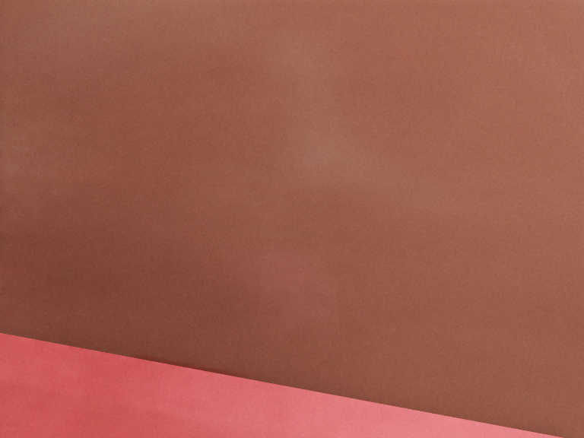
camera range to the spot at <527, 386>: 3.1 cm
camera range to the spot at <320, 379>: 3.3 cm
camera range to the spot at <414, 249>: 3.0 cm
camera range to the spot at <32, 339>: 3.7 cm
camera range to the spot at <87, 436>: 4.0 cm
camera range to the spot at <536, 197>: 2.8 cm
